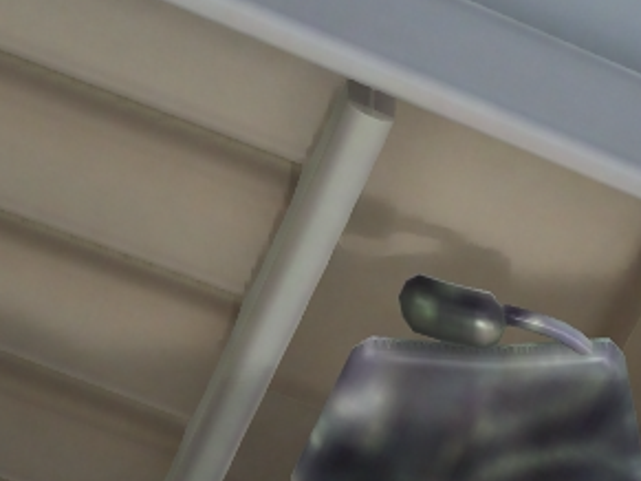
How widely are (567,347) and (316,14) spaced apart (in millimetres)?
37

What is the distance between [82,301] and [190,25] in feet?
0.11

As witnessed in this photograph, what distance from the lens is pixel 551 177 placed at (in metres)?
0.17

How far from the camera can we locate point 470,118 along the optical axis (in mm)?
145

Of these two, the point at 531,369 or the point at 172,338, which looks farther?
the point at 172,338

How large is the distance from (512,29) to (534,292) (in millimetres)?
31

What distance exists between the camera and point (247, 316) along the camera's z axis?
0.16 metres

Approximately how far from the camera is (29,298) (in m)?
0.17

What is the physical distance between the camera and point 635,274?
6.90 inches

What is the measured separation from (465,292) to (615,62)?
0.04 m

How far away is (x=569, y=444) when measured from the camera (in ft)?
0.47

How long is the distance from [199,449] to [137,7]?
0.04 m

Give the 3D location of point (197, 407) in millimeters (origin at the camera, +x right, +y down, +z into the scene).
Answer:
(-13, 18, 172)

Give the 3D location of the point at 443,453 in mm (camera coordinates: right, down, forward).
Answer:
(11, 19, 145)

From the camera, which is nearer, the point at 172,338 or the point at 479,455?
the point at 479,455

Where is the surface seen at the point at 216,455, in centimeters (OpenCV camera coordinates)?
(-1.1, 2.2, 16.5)

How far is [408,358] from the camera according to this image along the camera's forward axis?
141 millimetres

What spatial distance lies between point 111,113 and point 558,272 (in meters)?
0.05

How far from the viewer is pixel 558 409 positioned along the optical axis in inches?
5.59

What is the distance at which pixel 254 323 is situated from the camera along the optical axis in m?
0.16
